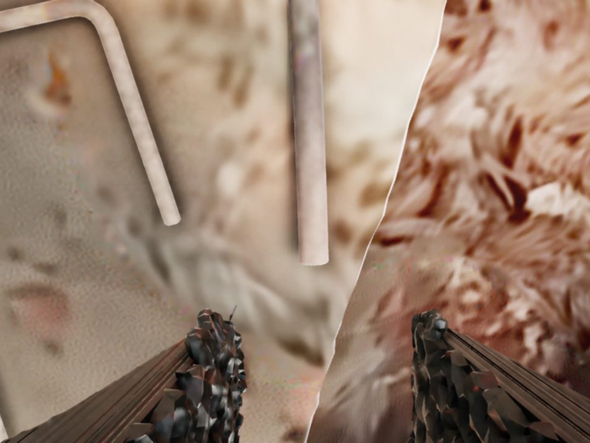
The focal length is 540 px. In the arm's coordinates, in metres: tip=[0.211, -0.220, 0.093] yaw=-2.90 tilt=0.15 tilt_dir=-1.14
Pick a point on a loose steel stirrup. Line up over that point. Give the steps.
Loose steel stirrup: at (118, 53)
Spot straight below the gripper: (322, 217)
Gap right in the image ≈ -0.056 m
Gap up in the image ≈ 0.045 m
Image right, in the arm's axes = (cos(yaw), sin(yaw)) = (cos(-2.90), sin(-2.90)) = (-0.971, -0.239)
Image up, in the arm's axes = (-sin(yaw), cos(yaw)) = (0.239, -0.971)
Move = gap right · image right + gap up · image up = -0.056 · (-0.971, -0.239) + 0.045 · (0.239, -0.971) = (0.065, -0.030) m
Goal = tip + move = (0.211, -0.220) + (0.065, -0.030) = (0.276, -0.250) m
Distance to move = √(0.065² + (-0.030)²) = 0.072 m
Already lined up (within 0.02 m)? 0.072 ≥ 0.02, so no
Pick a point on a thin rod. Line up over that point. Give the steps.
Thin rod: at (308, 199)
Spot straight below the gripper: (322, 217)
Gap right in the image ≈ -0.004 m
Gap up in the image ≈ 0.005 m
Image right, in the arm's axes = (cos(yaw), sin(yaw)) = (cos(-2.90), sin(-2.90)) = (-0.971, -0.239)
Image up, in the arm's axes = (-sin(yaw), cos(yaw)) = (0.239, -0.971)
Move = gap right · image right + gap up · image up = -0.004 · (-0.971, -0.239) + 0.005 · (0.239, -0.971) = (0.005, -0.004) m
Goal = tip + move = (0.211, -0.220) + (0.005, -0.004) = (0.216, -0.224) m
Distance to move = √(0.005² + (-0.004)²) = 0.006 m
Already lined up (within 0.02 m)? 0.006 < 0.02, so yes
